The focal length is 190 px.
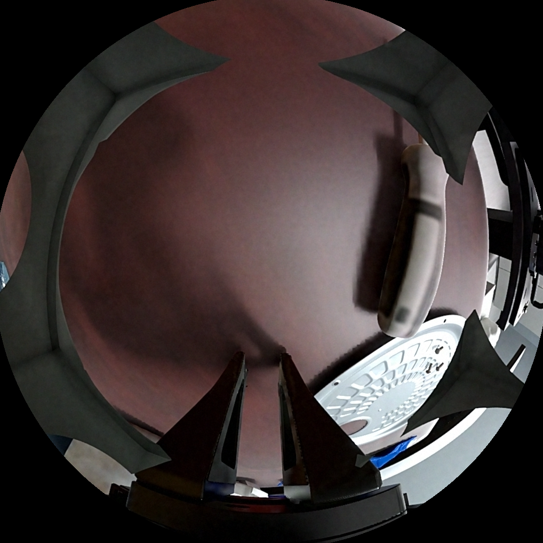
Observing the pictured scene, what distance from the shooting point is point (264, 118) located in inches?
2.43

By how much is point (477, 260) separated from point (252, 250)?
6.42 inches

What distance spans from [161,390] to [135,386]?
0.098 ft

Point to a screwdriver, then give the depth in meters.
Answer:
(423, 246), 0.057 meters

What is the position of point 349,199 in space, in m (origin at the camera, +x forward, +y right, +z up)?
(0.073, 0.033, 0.031)

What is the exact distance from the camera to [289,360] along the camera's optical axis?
0.09m

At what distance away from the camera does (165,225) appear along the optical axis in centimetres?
7.5

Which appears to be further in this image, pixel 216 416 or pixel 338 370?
pixel 338 370

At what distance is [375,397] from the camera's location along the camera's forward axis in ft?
0.39

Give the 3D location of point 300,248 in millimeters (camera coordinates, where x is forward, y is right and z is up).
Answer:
(80, 12, 10)

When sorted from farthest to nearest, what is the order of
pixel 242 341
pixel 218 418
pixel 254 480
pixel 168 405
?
pixel 254 480 > pixel 168 405 > pixel 242 341 > pixel 218 418

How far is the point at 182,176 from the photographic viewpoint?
0.07 meters

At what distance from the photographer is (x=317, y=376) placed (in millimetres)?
104

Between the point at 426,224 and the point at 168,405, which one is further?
the point at 168,405

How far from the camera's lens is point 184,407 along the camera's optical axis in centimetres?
11.7

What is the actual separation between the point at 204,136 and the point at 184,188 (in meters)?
0.02

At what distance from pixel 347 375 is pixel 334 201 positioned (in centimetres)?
9.4

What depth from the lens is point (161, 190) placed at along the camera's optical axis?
70 mm
